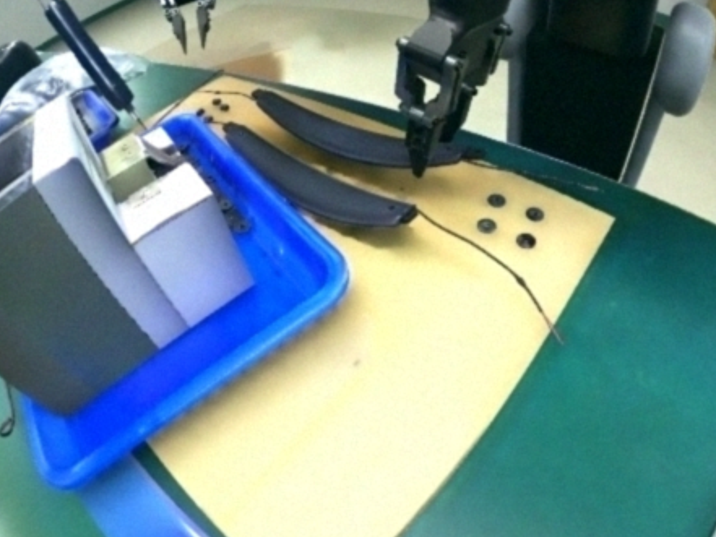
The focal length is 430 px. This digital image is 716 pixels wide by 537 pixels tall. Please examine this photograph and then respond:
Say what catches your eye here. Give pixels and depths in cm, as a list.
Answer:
- blue tray (289, 260): 30.6 cm

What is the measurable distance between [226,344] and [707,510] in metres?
0.316

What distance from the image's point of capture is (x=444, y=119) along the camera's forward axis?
0.854ft

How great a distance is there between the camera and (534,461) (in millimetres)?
203

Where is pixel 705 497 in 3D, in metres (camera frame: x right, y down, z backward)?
(0.193, 0.135, -0.162)

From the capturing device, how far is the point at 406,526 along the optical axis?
0.628 feet

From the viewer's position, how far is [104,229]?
0.202 metres

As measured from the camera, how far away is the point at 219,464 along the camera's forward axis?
0.225m

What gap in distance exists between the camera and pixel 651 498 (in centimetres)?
17.3

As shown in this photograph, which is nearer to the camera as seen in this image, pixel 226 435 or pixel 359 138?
pixel 226 435

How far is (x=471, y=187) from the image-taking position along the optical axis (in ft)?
1.143

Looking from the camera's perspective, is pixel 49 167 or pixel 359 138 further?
pixel 359 138

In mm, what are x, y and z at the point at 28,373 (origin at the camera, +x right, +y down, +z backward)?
(-207, 64, -208)

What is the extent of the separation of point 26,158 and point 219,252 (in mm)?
171

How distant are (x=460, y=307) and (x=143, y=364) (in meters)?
0.221

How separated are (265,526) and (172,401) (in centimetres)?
8.4

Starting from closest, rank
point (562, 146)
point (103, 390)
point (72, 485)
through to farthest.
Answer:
point (72, 485) → point (103, 390) → point (562, 146)

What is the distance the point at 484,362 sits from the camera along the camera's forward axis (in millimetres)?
245
